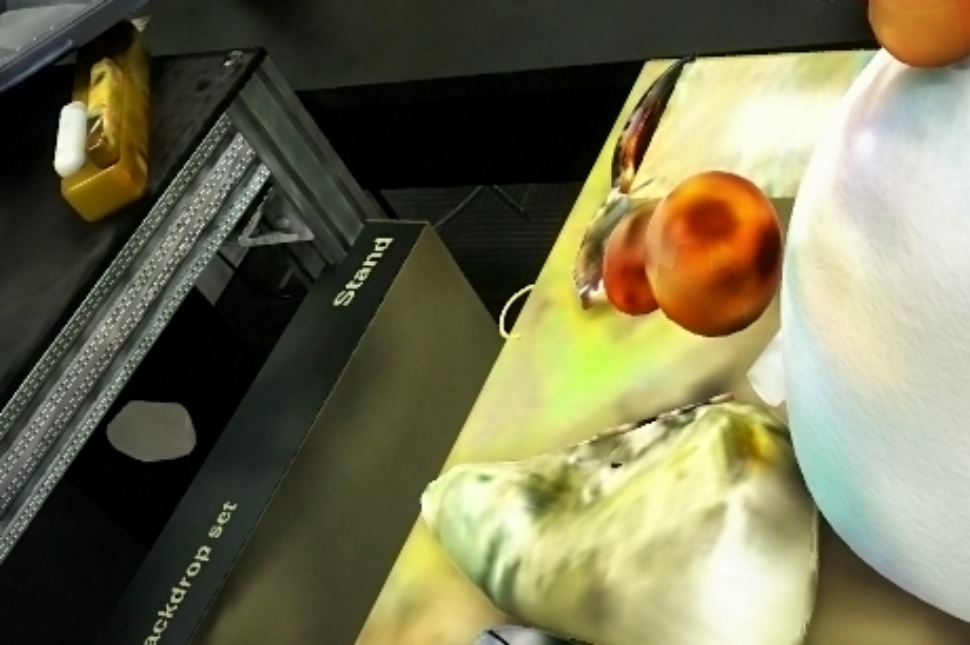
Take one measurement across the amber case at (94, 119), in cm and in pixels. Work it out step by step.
Physical size: about 5.0 cm
Endpoints: (59, 118), (149, 121)
Size in pixels = sqrt((149 - 59)^2 + (121 - 118)^2) = 90 px
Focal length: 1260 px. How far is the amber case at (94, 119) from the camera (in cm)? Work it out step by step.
Distance = focal length * physical size / size in pixels = 1260 * 5.0 / 90 = 70.0 cm
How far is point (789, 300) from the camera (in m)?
0.354
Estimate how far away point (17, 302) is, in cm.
67.0
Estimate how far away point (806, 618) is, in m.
0.431
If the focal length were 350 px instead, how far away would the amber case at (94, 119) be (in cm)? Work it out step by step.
Distance = focal length * physical size / size in pixels = 350 * 5.0 / 90 = 19.4 cm
